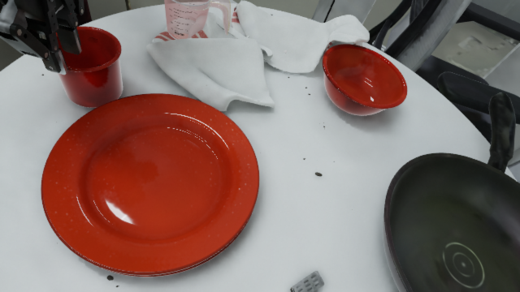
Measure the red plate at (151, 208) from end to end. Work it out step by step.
Physical size ~ 25.4 cm
Edge pixels: (41, 184), (259, 184)
Size in the image = 259 - 41 = 218 px
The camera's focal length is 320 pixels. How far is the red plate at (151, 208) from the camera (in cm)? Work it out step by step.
Depth = focal length * physical size / size in the image = 320 * 25.4 / 218 = 37.3 cm
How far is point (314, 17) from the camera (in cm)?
161.1
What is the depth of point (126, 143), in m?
0.44
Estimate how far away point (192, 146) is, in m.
0.46
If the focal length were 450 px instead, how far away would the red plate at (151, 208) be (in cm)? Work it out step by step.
Depth = focal length * physical size / size in the image = 450 * 25.4 / 218 = 52.4 cm
